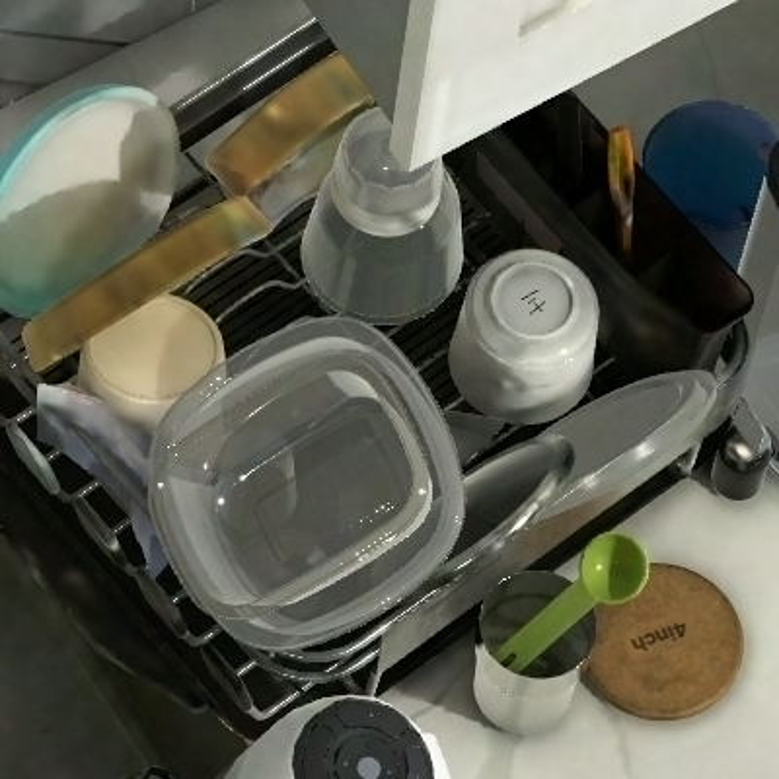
Input: Does the width of the clear lunchbox exceed 0.4 m?
Output: No.
Input: distance from camera to the orange handled utensil at column 616, row 145 (m)?
Output: Approx. 2.67 m.
